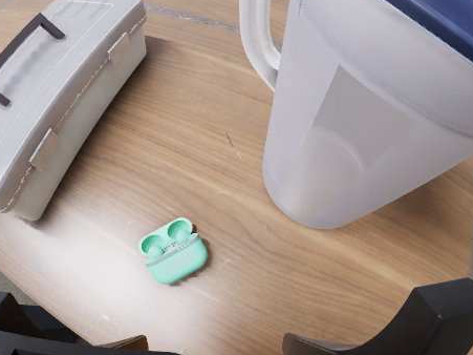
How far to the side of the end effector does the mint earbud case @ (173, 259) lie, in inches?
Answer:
left: 1.5 inches
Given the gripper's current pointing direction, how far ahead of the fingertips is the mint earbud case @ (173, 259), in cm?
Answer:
12.8 centimeters
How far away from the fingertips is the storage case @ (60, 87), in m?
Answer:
0.270 meters
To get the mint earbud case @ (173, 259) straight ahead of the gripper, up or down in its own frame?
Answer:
down
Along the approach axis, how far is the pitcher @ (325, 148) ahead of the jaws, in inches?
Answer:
2.7 inches
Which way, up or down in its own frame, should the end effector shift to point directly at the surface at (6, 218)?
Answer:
down
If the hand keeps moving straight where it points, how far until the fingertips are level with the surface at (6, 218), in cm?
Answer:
17.8 centimeters
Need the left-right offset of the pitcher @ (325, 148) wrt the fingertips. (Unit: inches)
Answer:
right: 2.7 inches
